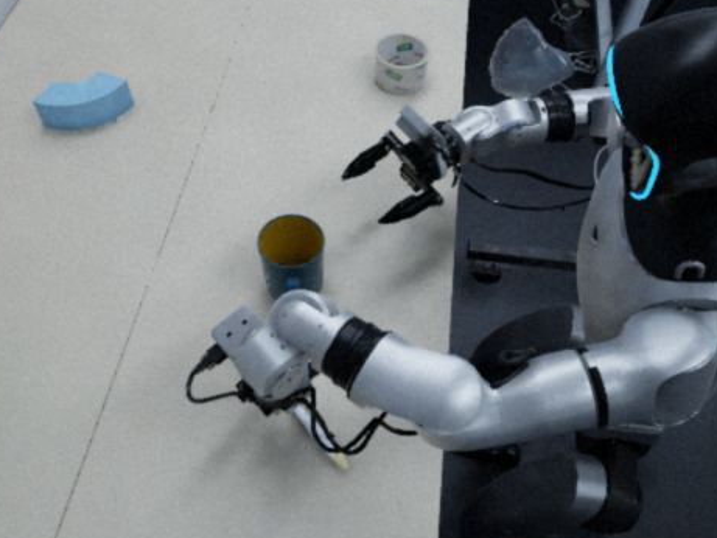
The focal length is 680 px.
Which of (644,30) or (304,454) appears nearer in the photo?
(644,30)

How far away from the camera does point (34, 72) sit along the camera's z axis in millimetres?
1117

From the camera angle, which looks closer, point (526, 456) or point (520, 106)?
point (520, 106)

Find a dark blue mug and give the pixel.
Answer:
(286, 260)

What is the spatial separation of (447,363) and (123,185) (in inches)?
24.68

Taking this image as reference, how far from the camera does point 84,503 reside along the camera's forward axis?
73.5 centimetres

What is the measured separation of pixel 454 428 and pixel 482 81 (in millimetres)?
1954

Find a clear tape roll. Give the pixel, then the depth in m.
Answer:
(402,80), 1.083 m

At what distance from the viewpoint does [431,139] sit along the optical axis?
2.634 ft

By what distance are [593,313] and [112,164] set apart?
2.345 feet

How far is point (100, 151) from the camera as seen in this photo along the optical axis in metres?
1.022

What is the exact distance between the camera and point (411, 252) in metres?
0.934

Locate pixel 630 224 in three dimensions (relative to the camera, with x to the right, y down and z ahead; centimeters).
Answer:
(24.5, -4.0, 61.5)

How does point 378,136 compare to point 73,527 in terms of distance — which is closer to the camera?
point 73,527

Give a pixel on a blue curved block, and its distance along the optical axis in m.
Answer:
[80, 109], 1.015 m

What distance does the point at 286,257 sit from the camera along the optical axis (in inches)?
35.88

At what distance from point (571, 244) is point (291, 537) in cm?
142.8

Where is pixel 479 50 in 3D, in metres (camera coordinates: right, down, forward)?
(0.427, -0.770, 2.401)

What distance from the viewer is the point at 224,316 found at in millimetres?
869

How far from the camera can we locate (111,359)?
83.0 cm
